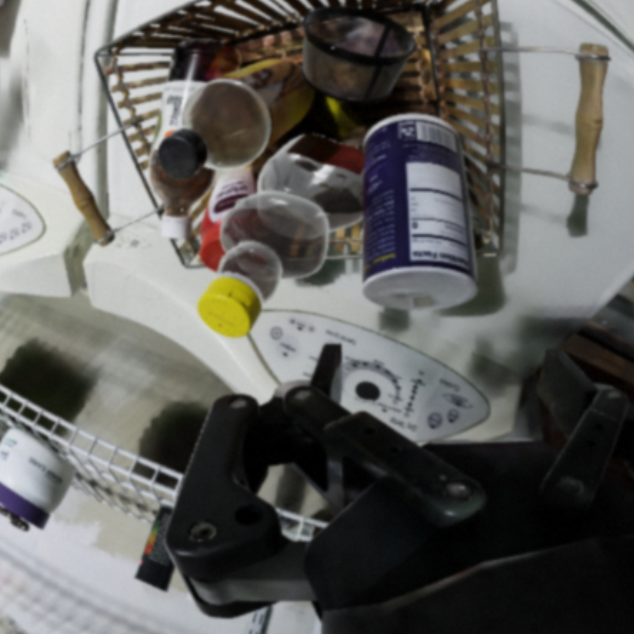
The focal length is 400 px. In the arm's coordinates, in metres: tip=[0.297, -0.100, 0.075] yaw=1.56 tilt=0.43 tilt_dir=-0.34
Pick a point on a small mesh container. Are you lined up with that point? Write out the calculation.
Small mesh container: at (370, 57)
Where the gripper would land: (448, 208)
Error right in the image ~ -0.063 m
Error up in the image ~ 0.094 m
Image right, in the arm's axes = (cos(yaw), sin(yaw)) = (cos(1.56), sin(1.56)) = (0.011, 1.000)
Image up, in the arm's axes = (-sin(yaw), cos(yaw)) = (-1.000, 0.011)
Move = error right * image right + error up * image up = -0.063 * (0.011, 1.000) + 0.094 * (-1.000, 0.011) = (-0.095, -0.062) m
New position = tip + move = (0.297, -0.100) + (-0.095, -0.062) = (0.202, -0.162) m
Length of the move = sqrt((-0.095)**2 + (-0.062)**2) = 0.113 m
Lined up (within 0.02 m)? 0.113 >= 0.02, so no
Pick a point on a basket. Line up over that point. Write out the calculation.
Basket: at (279, 39)
Where the gripper would land: (448, 208)
Error right in the image ~ -0.163 m
Error up in the image ~ 0.105 m
Image right, in the arm's axes = (cos(yaw), sin(yaw)) = (cos(1.56), sin(1.56)) = (0.011, 1.000)
Image up, in the arm's axes = (-sin(yaw), cos(yaw)) = (-1.000, 0.011)
Move = error right * image right + error up * image up = -0.163 * (0.011, 1.000) + 0.105 * (-1.000, 0.011) = (-0.107, -0.162) m
New position = tip + move = (0.297, -0.100) + (-0.107, -0.162) = (0.190, -0.262) m
Length of the move = sqrt((-0.107)**2 + (-0.162)**2) = 0.194 m
Already lined up (within 0.02 m)? 0.194 >= 0.02, so no
